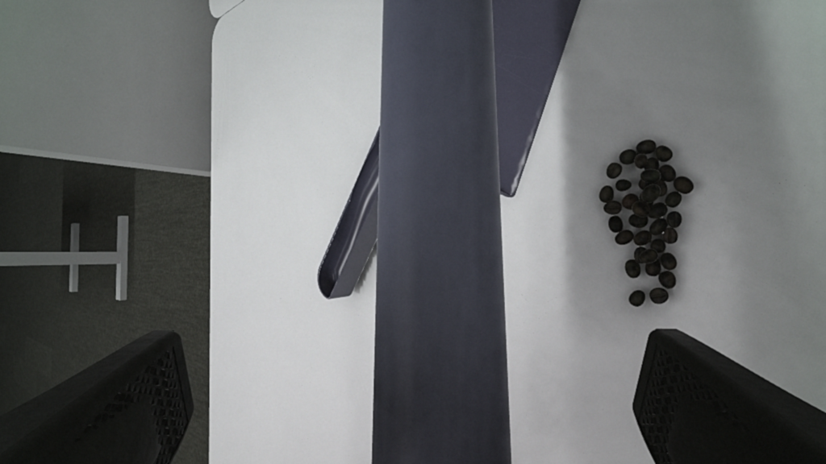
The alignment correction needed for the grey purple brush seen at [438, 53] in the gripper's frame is 5 millimetres right and 61 millimetres up.
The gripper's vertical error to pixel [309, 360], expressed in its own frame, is 219 millimetres down.
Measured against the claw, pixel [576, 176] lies right.
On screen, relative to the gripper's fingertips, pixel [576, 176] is higher.
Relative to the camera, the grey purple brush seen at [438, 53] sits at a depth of 99 millimetres.
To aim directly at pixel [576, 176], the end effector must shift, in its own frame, down.
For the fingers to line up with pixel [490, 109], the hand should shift 16 millimetres right.
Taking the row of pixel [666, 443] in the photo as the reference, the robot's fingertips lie above it.
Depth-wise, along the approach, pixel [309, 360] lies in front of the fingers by 294 millimetres.
